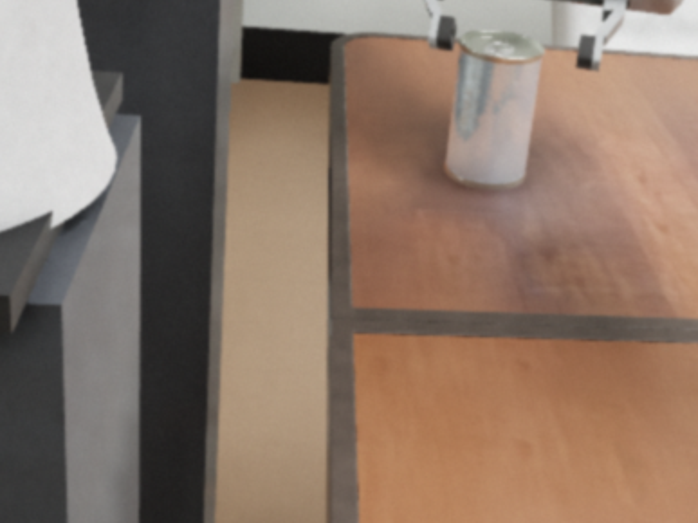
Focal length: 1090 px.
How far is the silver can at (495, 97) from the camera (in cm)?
70.6
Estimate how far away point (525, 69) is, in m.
0.662
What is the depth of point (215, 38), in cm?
80.3
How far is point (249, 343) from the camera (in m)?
1.755
